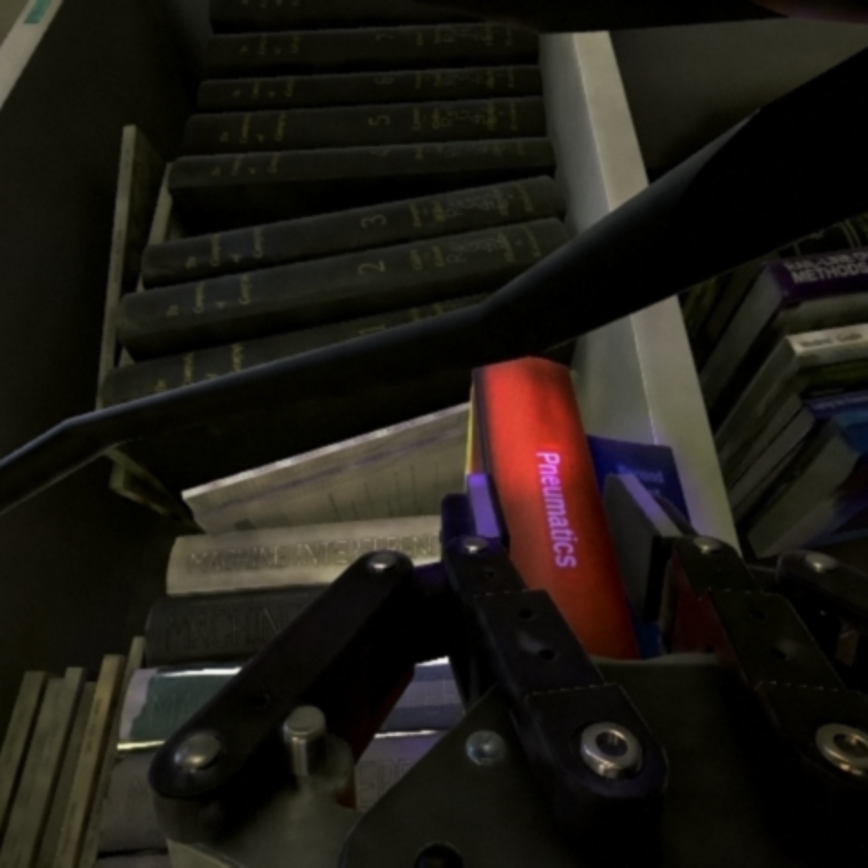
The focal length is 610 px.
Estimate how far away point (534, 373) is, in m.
0.187
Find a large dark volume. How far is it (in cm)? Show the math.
Location: (449, 217)
Endpoints: (141, 266), (564, 197)
Apparent size = sqrt((564 - 141)**2 + (266 - 197)**2) = 429 px
Real size ~ 28.2 cm
Depth = focal length * real size / apparent size = 610 * 28.2 / 429 = 40.1 cm
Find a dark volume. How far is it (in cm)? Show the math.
Location: (413, 46)
Endpoints: (206, 58), (538, 42)
Apparent size = sqrt((538 - 206)**2 + (58 - 42)**2) = 332 px
Real size ~ 28.0 cm
Depth = focal length * real size / apparent size = 610 * 28.0 / 332 = 51.4 cm
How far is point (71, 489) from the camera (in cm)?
44.0
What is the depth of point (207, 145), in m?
0.479
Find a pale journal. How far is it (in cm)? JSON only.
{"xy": [297, 467], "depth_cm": 35.2}
